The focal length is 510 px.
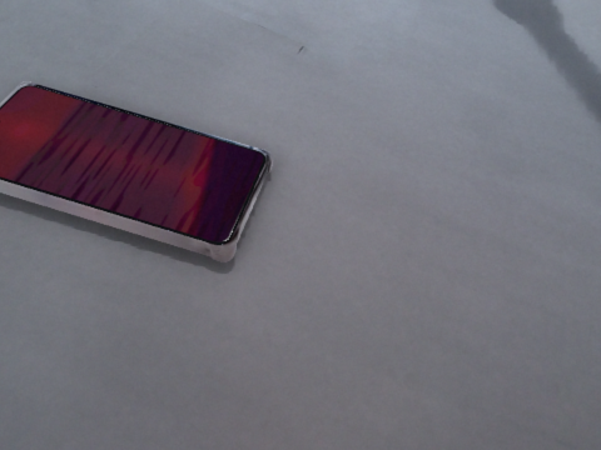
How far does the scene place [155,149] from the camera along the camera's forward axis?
0.303 meters

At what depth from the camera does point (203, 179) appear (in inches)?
11.56

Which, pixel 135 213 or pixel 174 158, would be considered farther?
pixel 174 158

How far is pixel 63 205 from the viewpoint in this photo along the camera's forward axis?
273 mm

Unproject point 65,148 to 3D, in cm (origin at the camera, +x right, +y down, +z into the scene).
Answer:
(-13.6, -4.5, 29.3)

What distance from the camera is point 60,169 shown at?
0.283 meters

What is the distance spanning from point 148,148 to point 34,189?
2.60 inches

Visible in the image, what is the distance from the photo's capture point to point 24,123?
0.987 ft

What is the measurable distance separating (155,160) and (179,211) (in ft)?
0.136

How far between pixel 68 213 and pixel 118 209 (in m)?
0.030

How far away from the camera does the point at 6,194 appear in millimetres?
279

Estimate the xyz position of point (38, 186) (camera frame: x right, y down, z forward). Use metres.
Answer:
(-0.142, -0.021, 0.274)

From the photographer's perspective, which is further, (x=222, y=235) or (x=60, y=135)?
(x=60, y=135)

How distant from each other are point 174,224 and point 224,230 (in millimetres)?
27

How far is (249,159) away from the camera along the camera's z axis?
309mm

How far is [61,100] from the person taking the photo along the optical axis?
1.040 ft
